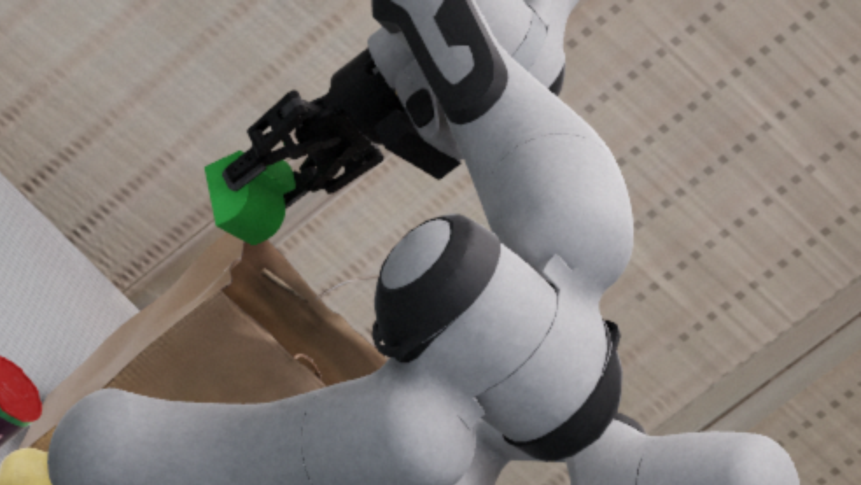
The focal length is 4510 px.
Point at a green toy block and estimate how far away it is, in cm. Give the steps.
Location: (252, 217)
Edge pixels: (212, 204), (295, 188)
Size in pixels = √((295 - 212)² + (204 - 188)²) = 85 px
Actual size ≈ 7.7 cm
Depth = focal length · actual size / size in pixels = 4510 · 7.7 / 85 = 408.6 cm
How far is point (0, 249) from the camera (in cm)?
434.2
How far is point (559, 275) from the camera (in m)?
3.410
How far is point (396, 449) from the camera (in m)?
3.368
